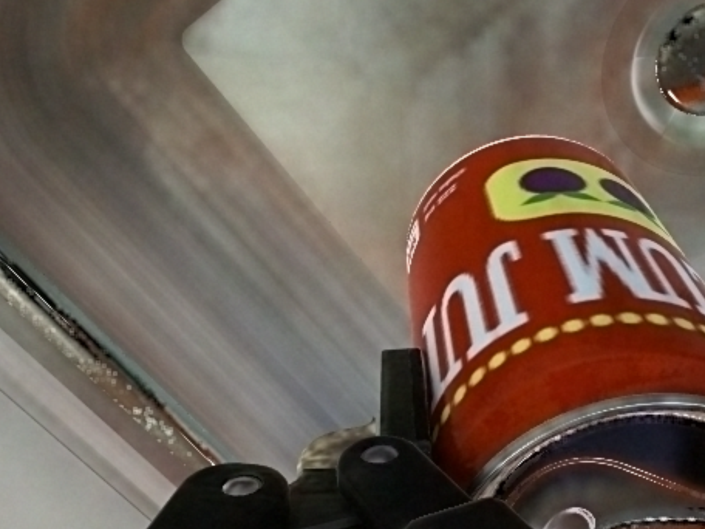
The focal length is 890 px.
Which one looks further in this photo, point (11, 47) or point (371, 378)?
point (371, 378)

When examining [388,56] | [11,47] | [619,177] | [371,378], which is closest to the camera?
[619,177]

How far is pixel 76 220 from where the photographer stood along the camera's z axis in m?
0.30

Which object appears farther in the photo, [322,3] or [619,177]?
[322,3]

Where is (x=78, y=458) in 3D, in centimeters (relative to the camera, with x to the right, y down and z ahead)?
(-8.9, 6.3, 29.1)

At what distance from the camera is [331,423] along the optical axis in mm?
373

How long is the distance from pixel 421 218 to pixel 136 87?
0.609ft

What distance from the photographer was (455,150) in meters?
0.36

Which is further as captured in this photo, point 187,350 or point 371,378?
point 371,378

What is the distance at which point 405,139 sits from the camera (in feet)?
1.17

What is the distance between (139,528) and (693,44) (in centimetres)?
27.4

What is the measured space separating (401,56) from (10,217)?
156 millimetres

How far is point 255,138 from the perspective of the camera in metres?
0.36

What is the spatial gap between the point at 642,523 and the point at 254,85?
0.26 m

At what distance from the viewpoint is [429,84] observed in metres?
0.35

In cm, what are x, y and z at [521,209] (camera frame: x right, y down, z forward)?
(3.1, -1.0, 16.3)

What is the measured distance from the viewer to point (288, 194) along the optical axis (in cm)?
36.8

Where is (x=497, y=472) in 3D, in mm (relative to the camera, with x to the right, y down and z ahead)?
(19, 27, 114)

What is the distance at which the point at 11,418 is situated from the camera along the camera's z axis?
11.16 inches

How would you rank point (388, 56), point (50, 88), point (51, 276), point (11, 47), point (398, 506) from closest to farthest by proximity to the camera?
point (398, 506), point (51, 276), point (11, 47), point (50, 88), point (388, 56)

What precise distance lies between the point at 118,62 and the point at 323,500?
260mm

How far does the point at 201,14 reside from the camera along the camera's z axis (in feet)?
1.11

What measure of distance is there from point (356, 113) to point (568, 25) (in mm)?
87
